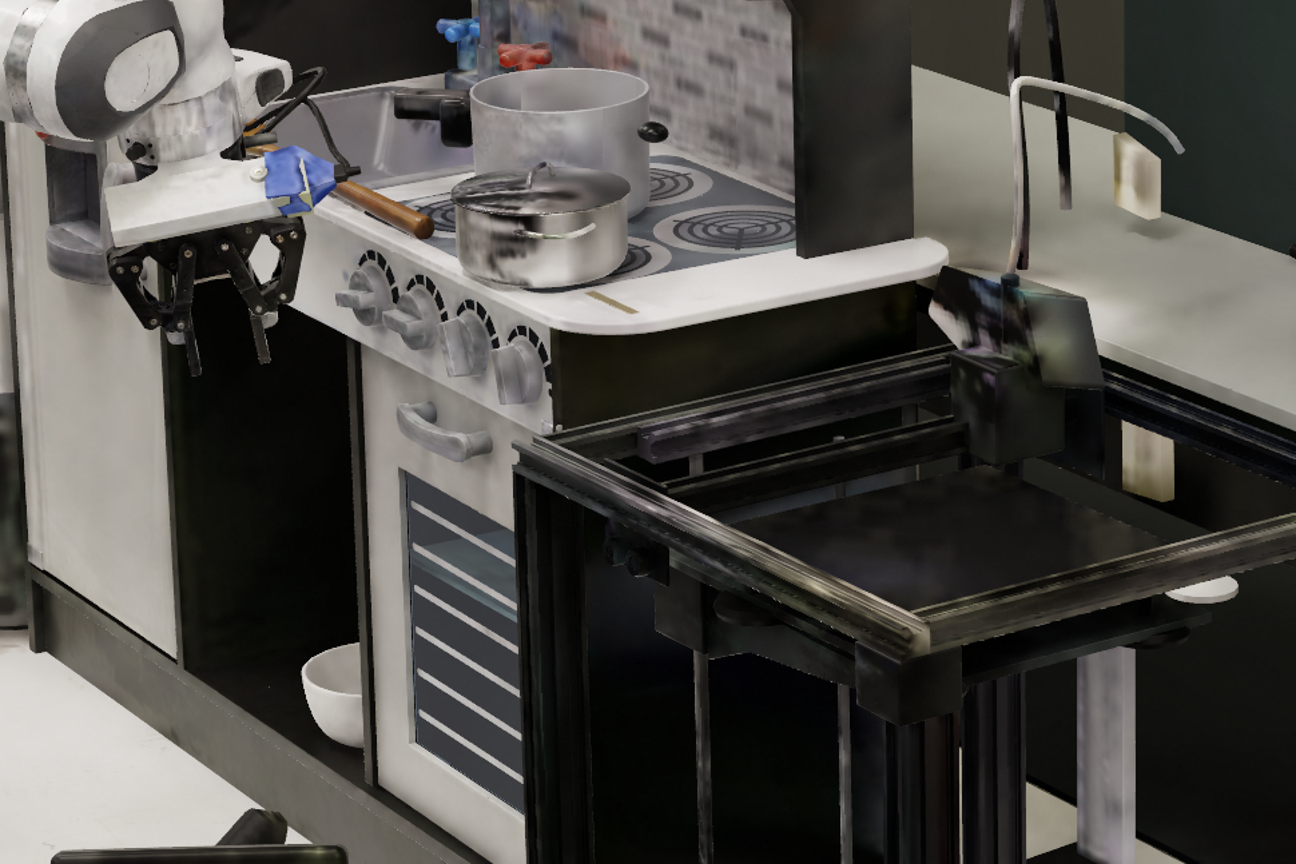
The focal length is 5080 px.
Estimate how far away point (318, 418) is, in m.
3.947
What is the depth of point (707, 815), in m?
3.265
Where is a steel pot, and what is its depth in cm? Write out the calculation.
Pixel: (560, 259)
Edge pixels: (455, 242), (627, 236)
Apparent size = √((627 − 455)² + (242 − 236)²) = 172 px
True size ≈ 11.4 cm
Distance = focal length × true size / apparent size = 5080 × 11.4 / 172 = 336.7 cm
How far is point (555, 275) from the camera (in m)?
3.347
